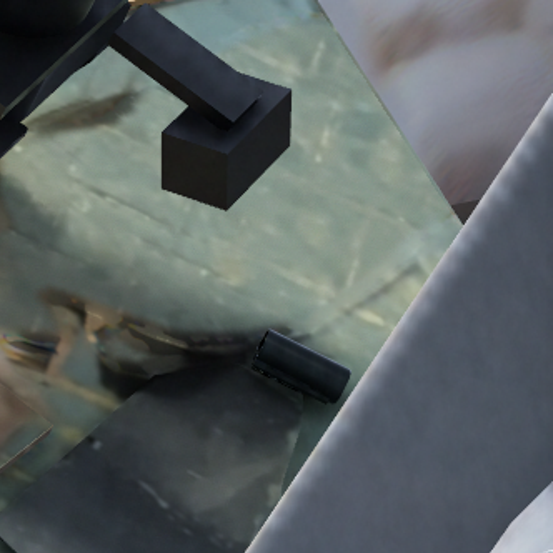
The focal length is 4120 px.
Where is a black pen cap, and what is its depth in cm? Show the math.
Position in the image: (288, 355)
Opposite edges: (258, 346), (343, 389)
Apparent size = √((343 − 258)² + (389 − 346)²) = 95 px
Physical size ≈ 3.4 cm
Depth = focal length × physical size ÷ apparent size = 4120 × 3.4 ÷ 95 = 147.5 cm
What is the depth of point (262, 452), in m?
1.400
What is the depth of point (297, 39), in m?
1.537
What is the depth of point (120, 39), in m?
1.308
